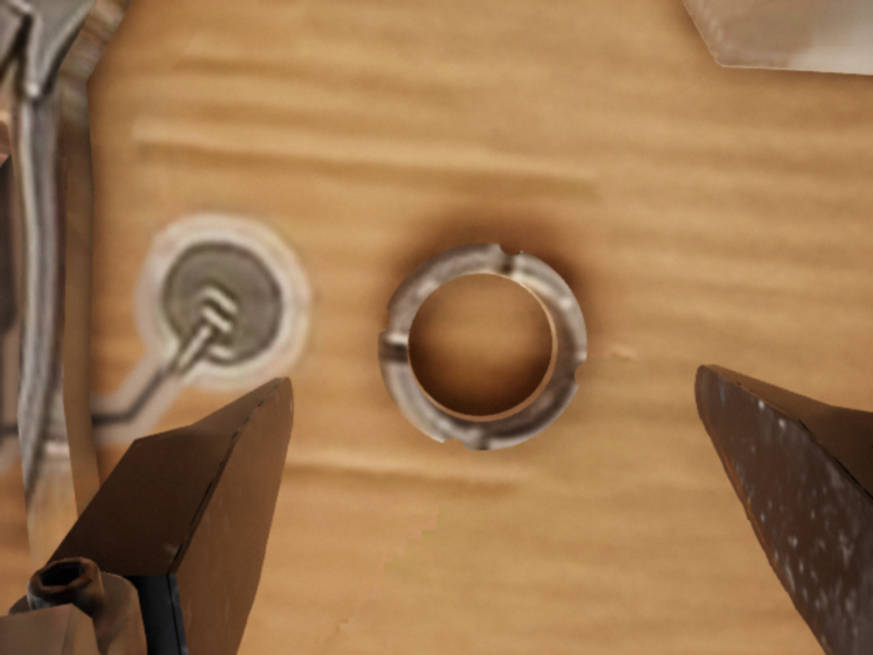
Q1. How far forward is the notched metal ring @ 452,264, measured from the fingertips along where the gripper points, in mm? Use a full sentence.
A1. In the gripper's forward direction, the gap from the tips to the notched metal ring @ 452,264 measures 28mm.

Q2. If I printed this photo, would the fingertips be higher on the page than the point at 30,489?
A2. Yes.

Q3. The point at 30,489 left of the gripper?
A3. yes

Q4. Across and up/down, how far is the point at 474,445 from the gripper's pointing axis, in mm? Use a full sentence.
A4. To line the gripper up with the point at 474,445 in its own frame, it should move 2mm left and 21mm down.

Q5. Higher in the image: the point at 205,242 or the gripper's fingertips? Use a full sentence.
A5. The point at 205,242 is higher in the image.

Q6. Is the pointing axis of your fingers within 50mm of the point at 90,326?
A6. no

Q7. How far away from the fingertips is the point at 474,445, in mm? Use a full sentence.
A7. The distance from the fingertips to the point at 474,445 is 28mm.

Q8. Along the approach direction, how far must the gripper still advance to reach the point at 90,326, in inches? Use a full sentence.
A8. The axial distance from the jaws to the point at 90,326 is 1.2in.

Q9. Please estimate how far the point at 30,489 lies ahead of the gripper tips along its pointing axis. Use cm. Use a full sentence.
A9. The point at 30,489 lies ahead of the gripper tips, along the gripper axis, by 1.4cm.

